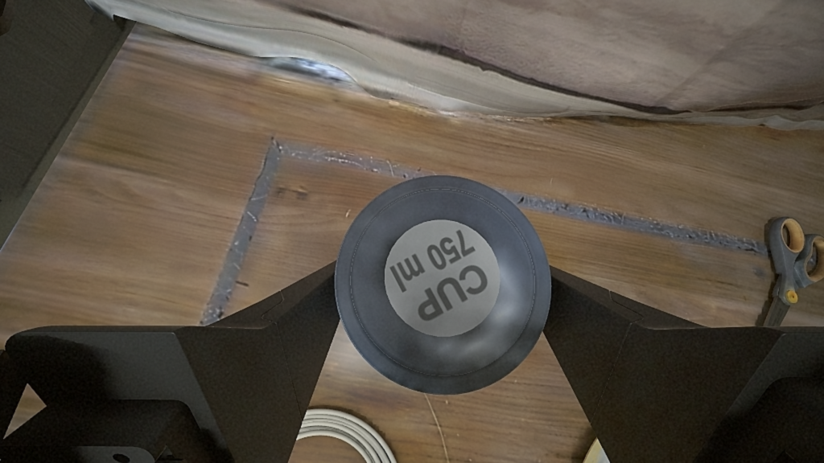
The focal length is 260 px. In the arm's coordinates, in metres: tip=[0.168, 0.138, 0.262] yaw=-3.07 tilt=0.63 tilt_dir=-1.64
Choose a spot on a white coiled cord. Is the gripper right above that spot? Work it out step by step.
White coiled cord: at (352, 425)
Going straight down, the gripper lands at: (405, 282)
Error right in the image ~ -0.049 m
Error up in the image ~ -0.133 m
Image right, in the arm's axes = (cos(yaw), sin(yaw)) = (cos(-3.07), sin(-3.07)) = (-0.997, -0.072)
Image up, in the arm's axes = (-sin(yaw), cos(yaw)) = (0.072, -0.997)
Move = error right * image right + error up * image up = -0.049 * (-0.997, -0.072) + (-0.133) * (0.072, -0.997) = (0.039, 0.136) m
New position = tip + move = (0.168, 0.138) + (0.039, 0.136) = (0.207, 0.274) m
Distance to move = sqrt(0.039**2 + 0.136**2) = 0.141 m
Lined up (within 0.02 m)? 0.141 >= 0.02, so no
